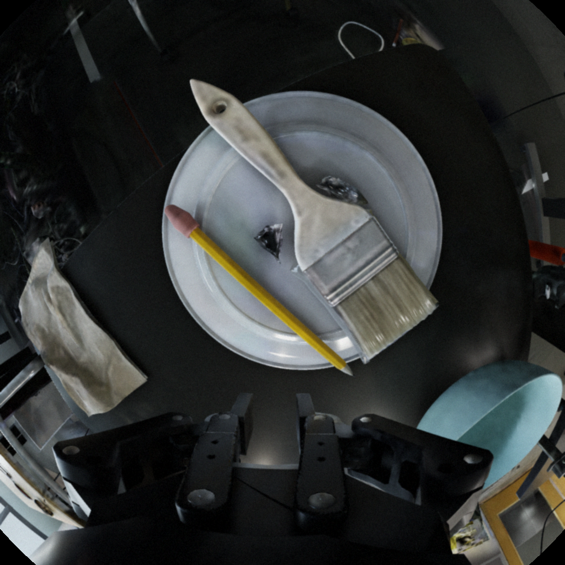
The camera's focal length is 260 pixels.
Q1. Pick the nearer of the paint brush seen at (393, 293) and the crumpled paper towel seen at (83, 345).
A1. the paint brush

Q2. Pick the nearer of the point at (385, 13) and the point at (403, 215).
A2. the point at (403, 215)

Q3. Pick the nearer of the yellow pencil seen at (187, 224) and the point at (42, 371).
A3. the yellow pencil seen at (187, 224)

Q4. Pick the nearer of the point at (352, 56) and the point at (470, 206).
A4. the point at (470, 206)

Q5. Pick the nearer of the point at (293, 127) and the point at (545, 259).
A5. the point at (293, 127)

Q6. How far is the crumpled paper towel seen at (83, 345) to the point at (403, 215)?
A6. 277 mm

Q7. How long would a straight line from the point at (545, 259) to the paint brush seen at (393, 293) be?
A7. 271 mm

